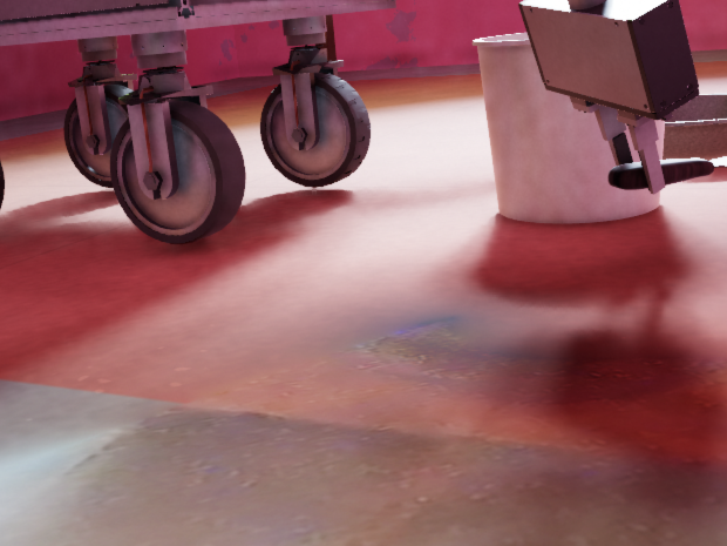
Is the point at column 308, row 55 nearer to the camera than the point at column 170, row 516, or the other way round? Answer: Pretty sure it's the point at column 170, row 516.
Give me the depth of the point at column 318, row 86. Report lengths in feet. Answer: About 4.3 ft from the camera.
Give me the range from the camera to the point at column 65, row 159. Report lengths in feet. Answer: I'd estimate 6.4 ft.
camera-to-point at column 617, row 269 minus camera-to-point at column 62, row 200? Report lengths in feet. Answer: Close to -2.0 ft.
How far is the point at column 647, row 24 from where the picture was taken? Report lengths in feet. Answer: The point at column 647, row 24 sits about 2.4 ft away.
